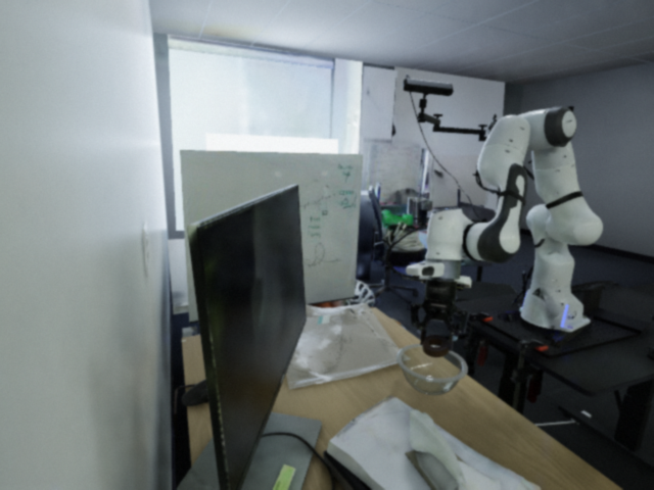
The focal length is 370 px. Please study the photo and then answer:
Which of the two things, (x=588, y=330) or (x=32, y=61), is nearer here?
(x=32, y=61)

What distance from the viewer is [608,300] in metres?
1.569

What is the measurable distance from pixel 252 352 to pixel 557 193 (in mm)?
1033

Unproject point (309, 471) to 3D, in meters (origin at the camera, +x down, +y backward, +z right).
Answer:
(0.432, -0.703, -0.034)

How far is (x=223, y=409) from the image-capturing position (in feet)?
1.379

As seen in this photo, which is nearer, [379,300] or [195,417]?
[195,417]

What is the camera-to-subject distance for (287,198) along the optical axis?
2.493 ft

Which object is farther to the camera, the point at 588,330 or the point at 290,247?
the point at 588,330

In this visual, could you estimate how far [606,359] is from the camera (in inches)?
42.93

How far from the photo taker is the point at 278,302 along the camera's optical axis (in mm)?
673

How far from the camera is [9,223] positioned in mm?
168

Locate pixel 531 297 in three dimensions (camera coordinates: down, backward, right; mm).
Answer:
(176, -1231, 684)

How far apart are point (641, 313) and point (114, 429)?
1.794 m

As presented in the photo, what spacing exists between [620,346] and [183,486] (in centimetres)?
130.3

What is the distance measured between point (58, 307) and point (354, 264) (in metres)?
1.422

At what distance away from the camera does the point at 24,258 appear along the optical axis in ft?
0.593

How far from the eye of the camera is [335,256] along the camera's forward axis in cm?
156.8
